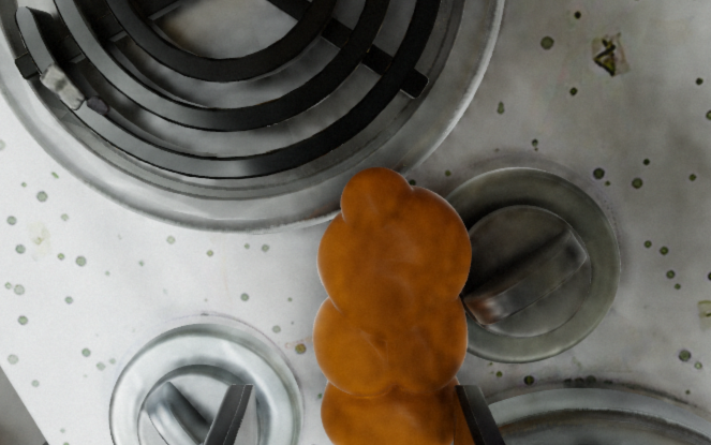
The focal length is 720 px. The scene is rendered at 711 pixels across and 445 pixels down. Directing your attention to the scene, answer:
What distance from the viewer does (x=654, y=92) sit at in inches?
7.32

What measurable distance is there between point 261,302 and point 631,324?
10.2cm

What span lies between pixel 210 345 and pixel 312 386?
1.22 inches

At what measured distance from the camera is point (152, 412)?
0.600 ft

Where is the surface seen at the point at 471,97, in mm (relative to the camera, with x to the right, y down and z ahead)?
(29, -32, 183)

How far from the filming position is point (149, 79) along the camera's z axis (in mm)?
178

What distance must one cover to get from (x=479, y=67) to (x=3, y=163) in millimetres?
128

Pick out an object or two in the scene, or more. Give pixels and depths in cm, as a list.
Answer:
- hob knob (526, 254): 18.2 cm

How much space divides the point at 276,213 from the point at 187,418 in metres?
0.06

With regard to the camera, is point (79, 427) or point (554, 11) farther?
point (79, 427)

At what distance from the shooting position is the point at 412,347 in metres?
0.17

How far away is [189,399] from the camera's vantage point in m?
0.19

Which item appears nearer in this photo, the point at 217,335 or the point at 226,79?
the point at 226,79

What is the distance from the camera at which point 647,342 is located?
0.20 m

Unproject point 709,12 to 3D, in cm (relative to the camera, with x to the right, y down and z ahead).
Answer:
(9.0, -5.3, 18.2)

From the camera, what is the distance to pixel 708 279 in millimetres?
194

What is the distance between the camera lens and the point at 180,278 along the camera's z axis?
7.73 inches
